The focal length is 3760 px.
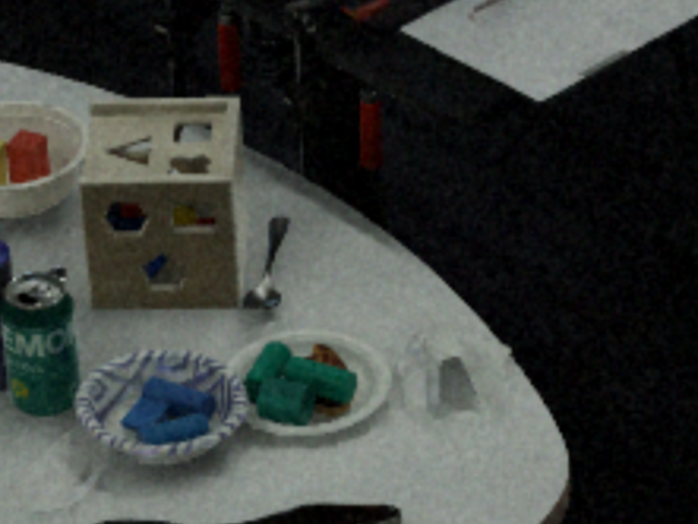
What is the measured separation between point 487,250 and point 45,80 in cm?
115.2

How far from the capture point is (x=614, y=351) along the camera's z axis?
4.630 meters

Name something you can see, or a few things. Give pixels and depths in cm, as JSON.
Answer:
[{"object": "white flat sheet", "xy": [513, 26], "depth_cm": 354.4}]

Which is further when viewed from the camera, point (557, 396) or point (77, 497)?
point (557, 396)

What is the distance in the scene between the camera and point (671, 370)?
4.594 metres

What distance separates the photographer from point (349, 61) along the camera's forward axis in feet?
11.554

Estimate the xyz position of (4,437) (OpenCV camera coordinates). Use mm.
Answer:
(-303, 155, 3305)

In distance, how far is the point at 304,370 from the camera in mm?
3301

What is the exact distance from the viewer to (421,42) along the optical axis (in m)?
3.532

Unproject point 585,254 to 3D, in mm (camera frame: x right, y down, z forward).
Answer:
(302, -10, 4803)

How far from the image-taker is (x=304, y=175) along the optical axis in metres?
3.626

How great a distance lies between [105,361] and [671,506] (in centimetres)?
116.9

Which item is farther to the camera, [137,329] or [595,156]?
[595,156]

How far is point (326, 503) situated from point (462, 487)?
0.132m

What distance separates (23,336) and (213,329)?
225mm

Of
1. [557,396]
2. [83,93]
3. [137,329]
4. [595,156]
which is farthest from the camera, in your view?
[595,156]

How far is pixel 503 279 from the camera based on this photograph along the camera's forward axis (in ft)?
15.633

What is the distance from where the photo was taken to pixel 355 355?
3365mm
